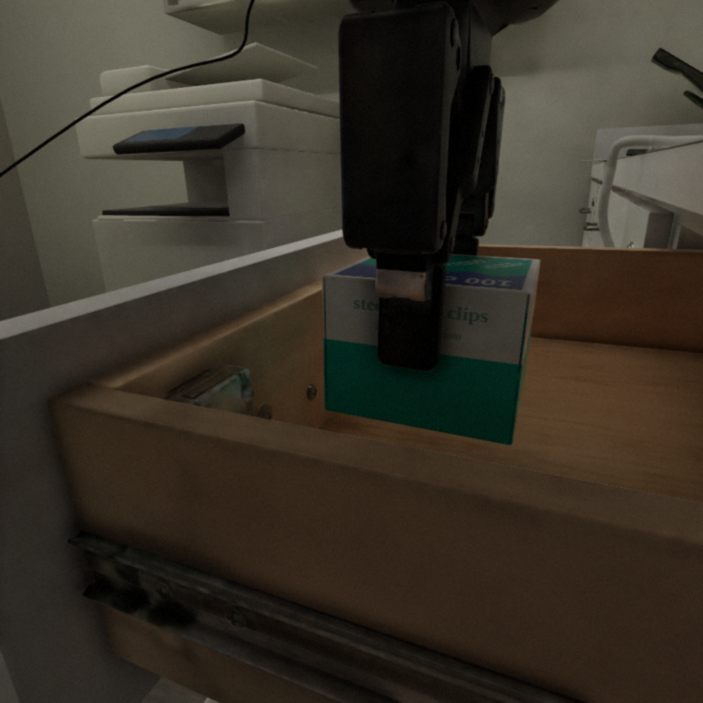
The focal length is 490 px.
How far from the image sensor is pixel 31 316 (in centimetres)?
15.1

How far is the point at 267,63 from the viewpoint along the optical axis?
142.8cm

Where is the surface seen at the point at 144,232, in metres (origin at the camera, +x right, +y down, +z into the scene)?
(-0.597, -0.341, 1.409)

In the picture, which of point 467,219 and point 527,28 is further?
point 527,28

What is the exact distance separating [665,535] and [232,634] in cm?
11.9

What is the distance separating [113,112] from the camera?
1.39m

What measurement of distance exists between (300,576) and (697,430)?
0.862 ft

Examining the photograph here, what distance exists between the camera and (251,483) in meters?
0.12

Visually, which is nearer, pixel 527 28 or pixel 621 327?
pixel 621 327

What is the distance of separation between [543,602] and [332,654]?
0.06 m

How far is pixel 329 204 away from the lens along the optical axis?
1.60m

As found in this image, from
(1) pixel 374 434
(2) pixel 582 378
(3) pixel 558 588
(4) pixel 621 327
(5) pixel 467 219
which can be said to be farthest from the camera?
(4) pixel 621 327

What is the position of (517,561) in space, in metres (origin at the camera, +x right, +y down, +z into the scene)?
(0.034, 0.043, 0.099)

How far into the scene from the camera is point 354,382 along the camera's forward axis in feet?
0.63

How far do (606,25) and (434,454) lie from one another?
1.82 meters

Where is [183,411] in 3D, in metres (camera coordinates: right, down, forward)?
(-0.046, 0.017, 0.135)

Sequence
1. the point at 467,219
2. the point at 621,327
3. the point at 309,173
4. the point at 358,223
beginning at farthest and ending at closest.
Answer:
the point at 309,173
the point at 621,327
the point at 467,219
the point at 358,223

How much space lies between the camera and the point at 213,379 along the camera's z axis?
182 millimetres

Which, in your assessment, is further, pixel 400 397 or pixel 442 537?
pixel 400 397

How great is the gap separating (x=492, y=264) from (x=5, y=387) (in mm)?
175

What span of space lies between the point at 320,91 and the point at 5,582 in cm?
199.5

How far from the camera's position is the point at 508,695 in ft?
0.34

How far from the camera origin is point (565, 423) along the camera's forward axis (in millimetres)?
292
